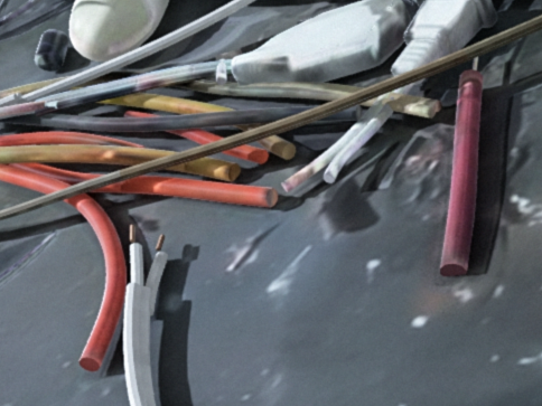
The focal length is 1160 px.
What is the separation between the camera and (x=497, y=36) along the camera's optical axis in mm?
390

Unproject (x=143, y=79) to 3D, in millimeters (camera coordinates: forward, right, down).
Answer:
(475, -51, -50)

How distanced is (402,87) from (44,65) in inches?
7.68

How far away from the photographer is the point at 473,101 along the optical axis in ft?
1.275

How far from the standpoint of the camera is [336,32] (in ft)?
1.444

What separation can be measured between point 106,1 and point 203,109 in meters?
0.085

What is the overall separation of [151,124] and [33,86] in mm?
88

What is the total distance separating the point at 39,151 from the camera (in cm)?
46.9

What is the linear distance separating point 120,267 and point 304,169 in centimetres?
7.0

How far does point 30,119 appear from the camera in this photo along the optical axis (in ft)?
1.658

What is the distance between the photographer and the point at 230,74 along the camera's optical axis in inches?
18.13

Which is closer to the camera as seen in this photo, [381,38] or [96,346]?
[96,346]

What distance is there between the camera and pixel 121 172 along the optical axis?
43.1 centimetres

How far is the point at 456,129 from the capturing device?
1.253 feet

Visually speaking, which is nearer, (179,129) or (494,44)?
(494,44)

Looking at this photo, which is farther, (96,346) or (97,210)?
(97,210)

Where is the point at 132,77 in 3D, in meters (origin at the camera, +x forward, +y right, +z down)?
(0.478, -0.055, -0.051)
